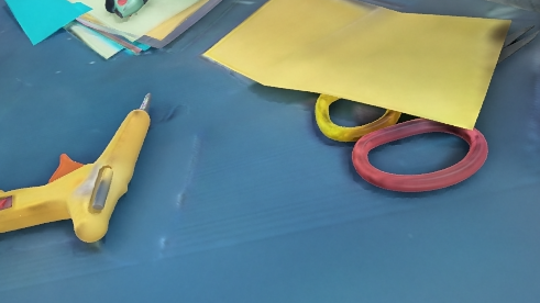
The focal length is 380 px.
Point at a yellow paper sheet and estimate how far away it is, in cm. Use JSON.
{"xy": [326, 60], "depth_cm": 31.7}
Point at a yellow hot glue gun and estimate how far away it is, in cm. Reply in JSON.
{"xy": [87, 208], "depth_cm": 24.3}
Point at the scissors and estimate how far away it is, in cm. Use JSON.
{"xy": [363, 133], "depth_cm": 26.5}
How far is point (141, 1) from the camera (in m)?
0.44
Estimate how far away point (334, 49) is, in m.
0.32
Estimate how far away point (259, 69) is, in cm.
33.3
